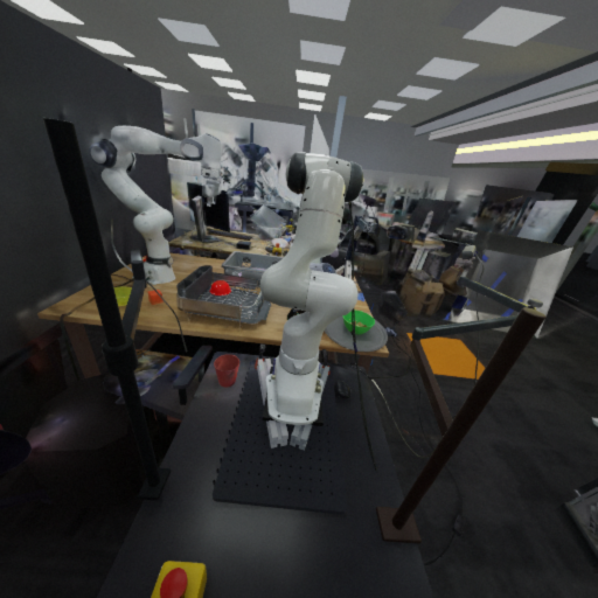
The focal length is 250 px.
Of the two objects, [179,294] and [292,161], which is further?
[179,294]

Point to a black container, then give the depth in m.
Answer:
(189, 292), 1.137 m

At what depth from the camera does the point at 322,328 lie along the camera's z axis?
0.67m

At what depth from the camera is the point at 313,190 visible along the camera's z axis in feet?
1.94

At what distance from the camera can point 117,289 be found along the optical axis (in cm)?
123.5

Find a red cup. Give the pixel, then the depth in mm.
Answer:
(226,379), 816 mm

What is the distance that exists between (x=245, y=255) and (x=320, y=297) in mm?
1241

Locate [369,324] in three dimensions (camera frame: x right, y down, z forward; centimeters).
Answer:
(35.5, 12.6, 125.8)

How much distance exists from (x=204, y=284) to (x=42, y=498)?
3.711ft

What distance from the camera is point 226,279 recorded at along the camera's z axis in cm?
138.6

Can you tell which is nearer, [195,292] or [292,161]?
[292,161]

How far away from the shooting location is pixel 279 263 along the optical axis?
2.084 feet

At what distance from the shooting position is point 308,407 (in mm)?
693

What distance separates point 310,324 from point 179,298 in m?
0.72

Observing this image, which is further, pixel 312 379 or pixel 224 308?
pixel 224 308

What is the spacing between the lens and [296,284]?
611 mm

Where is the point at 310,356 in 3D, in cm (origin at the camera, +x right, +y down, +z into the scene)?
(3.1, 16.4, 70.9)

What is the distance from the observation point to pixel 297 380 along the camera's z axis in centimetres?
70.0

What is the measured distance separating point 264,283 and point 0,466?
1053mm
